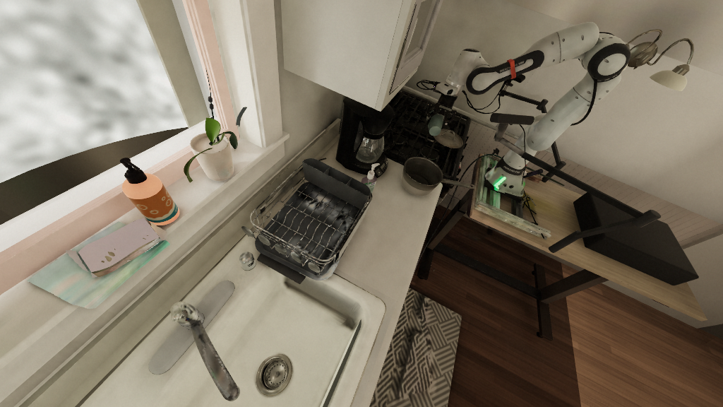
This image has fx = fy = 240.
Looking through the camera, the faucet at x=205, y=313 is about 673 millimeters away.
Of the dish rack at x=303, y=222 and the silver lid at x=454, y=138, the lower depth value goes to the dish rack.
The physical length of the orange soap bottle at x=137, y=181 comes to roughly 173 millimeters.
